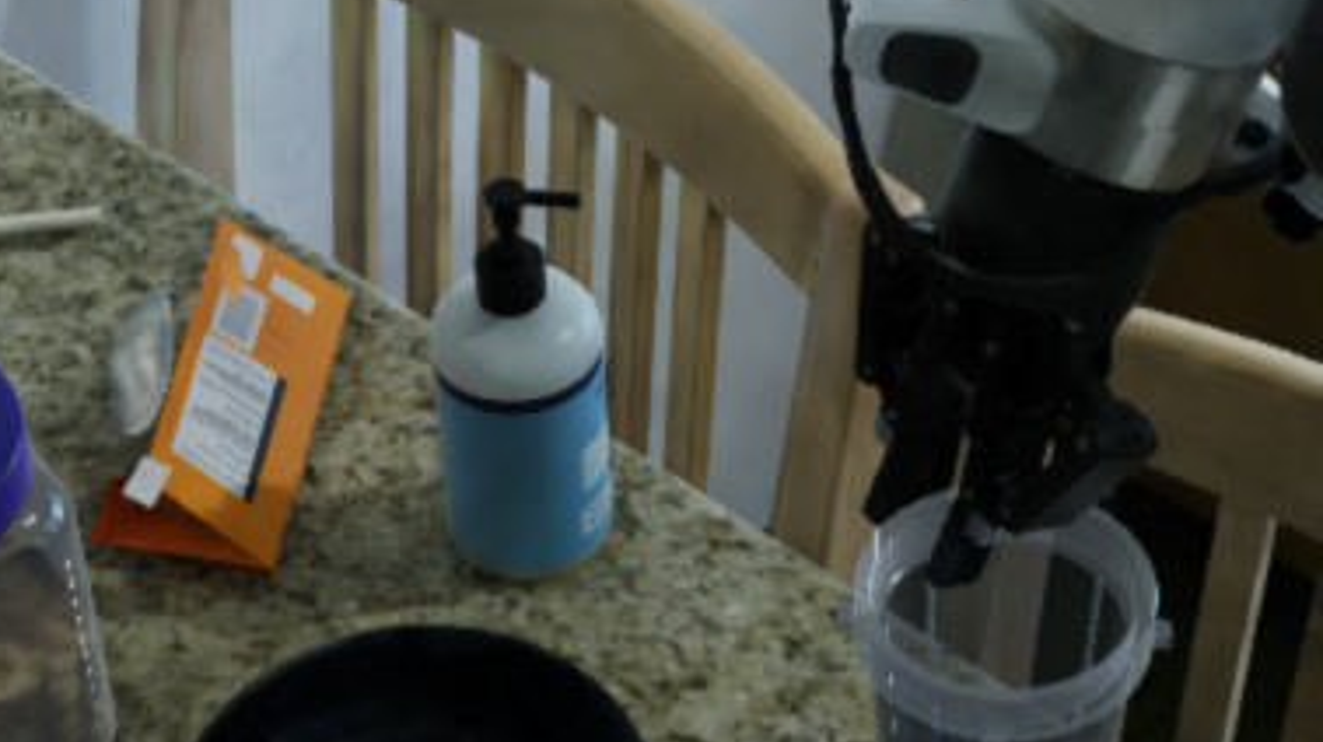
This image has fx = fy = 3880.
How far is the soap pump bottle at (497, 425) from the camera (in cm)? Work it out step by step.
Real span ~ 6.6 cm
Edges: (437, 431), (604, 416)
Span in the image = sqrt((604 - 437)**2 + (431 - 416)**2) = 168 px
Distance from the camera = focal length * real span / span in the image = 3880 * 6.6 / 168 = 152.4 cm
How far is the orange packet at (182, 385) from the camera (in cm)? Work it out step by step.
Real span ~ 9.2 cm
Edges: (108, 365), (314, 423)
Span in the image = sqrt((314 - 108)**2 + (423 - 365)**2) = 214 px
Distance from the camera = focal length * real span / span in the image = 3880 * 9.2 / 214 = 166.8 cm
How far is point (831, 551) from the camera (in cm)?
171.8
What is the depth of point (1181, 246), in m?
2.56
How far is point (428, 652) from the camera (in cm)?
148.3
